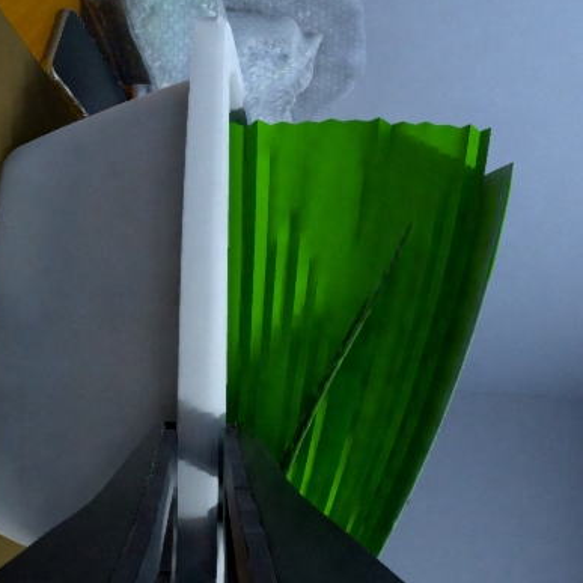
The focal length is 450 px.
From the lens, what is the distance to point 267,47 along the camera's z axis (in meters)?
0.50

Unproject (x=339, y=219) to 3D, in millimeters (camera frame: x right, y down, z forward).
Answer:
(14, -21, 130)

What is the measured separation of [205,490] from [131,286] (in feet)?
0.17

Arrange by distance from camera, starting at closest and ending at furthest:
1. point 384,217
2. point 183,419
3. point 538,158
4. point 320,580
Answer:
point 320,580 → point 183,419 → point 384,217 → point 538,158

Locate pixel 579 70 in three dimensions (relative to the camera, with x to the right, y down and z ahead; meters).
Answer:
(0.582, -0.446, 0.706)

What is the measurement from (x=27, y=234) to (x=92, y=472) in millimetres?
72

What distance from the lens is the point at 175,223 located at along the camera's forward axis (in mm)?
108

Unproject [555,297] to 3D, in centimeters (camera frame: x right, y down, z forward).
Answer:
(91.1, -0.3, 138.2)

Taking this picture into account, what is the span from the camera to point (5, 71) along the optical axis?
0.12 metres

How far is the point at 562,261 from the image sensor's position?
1.22 metres

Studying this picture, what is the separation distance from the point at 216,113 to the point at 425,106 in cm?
87.5

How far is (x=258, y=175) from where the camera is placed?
132 mm

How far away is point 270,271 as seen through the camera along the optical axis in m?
0.13

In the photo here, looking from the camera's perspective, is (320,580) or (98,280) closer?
(320,580)

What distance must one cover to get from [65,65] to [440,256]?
359 millimetres

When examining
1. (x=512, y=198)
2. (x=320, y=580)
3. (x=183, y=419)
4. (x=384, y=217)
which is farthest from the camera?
(x=512, y=198)

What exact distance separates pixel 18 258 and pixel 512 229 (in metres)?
1.24

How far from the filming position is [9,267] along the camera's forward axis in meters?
0.12

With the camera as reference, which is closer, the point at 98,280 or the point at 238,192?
the point at 98,280

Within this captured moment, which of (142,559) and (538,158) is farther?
(538,158)

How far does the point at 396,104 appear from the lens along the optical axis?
857mm

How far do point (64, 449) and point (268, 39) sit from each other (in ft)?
1.74

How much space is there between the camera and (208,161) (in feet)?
0.32
